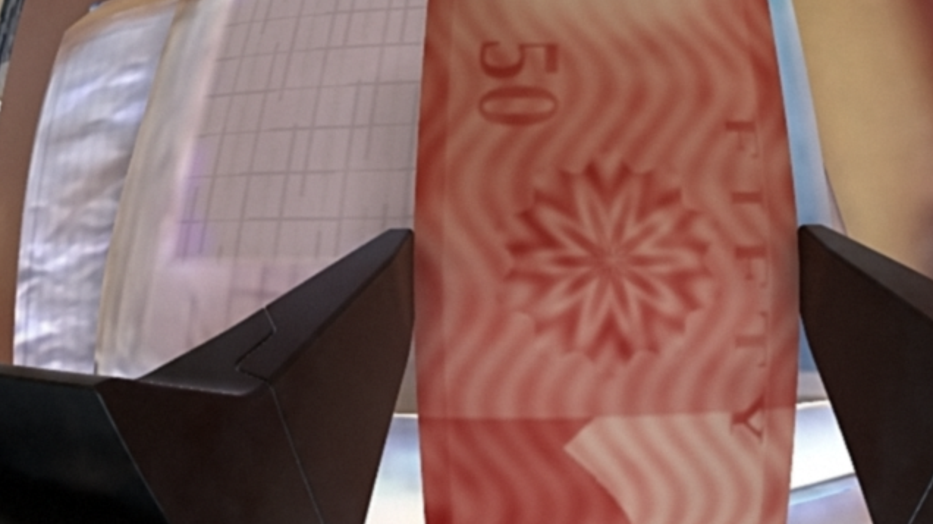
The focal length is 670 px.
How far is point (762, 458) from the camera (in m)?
0.11
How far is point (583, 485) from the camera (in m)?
0.11
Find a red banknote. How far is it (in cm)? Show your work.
Location: (643, 442)
Opposite edges: (413, 278), (799, 278)
Apparent size = 799 - 413 = 386 px
Real size ~ 6.5 cm
Depth = focal length * real size / apparent size = 670 * 6.5 / 386 = 11.3 cm
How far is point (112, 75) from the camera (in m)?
0.20
